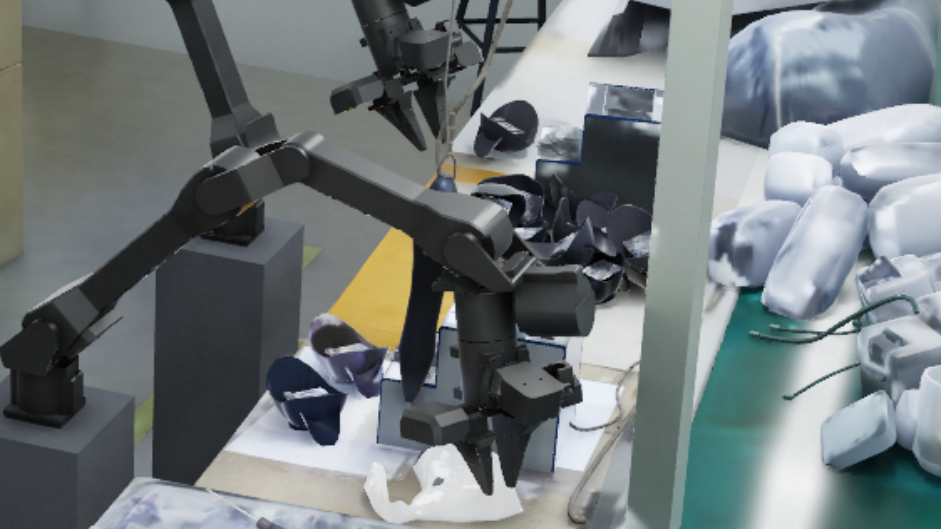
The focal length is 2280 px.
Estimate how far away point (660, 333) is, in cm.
218.2
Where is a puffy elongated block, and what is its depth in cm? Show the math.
Position in the image: (836, 210)
Opposite edges: (787, 239), (850, 270)
Apparent span = √((850 − 787)² + (270 − 239)²) = 70 px
True span ≈ 8.8 cm
Depth = focal length × true span / apparent span = 2280 × 8.8 / 70 = 286.6 cm
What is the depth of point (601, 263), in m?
2.759
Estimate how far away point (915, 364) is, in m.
2.515
